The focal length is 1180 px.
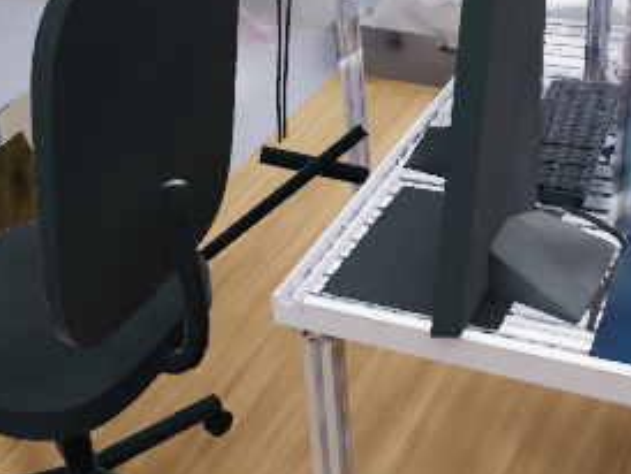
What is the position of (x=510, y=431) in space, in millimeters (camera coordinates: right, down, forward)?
(364, 366, 2262)

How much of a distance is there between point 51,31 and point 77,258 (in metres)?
0.32

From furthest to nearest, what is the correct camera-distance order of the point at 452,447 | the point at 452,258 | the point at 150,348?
the point at 452,447, the point at 150,348, the point at 452,258

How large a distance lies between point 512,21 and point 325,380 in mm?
485

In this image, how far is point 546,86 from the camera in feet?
5.88

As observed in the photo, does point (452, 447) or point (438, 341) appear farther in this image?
point (452, 447)

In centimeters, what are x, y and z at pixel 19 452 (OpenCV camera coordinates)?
(-58.2, 42.4, 228.4)

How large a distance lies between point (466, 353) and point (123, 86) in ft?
1.75

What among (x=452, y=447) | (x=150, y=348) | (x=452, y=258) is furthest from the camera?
(x=452, y=447)

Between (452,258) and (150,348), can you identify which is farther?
(150,348)

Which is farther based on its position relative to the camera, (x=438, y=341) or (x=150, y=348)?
(x=150, y=348)

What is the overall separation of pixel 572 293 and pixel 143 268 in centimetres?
63.3

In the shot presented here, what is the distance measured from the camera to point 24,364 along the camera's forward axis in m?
1.73

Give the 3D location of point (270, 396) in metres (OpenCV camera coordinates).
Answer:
(-0.091, 0.323, 2.385)

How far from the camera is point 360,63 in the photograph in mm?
2591

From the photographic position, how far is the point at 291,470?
220.2 cm

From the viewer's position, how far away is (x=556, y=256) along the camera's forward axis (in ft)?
4.43

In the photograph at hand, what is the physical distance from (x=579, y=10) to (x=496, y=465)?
822 millimetres

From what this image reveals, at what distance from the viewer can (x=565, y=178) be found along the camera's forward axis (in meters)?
1.51

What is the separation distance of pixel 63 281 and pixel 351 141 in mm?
632

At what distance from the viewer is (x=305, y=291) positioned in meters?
1.38

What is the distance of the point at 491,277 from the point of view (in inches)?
52.69

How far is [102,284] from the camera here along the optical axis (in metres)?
1.57
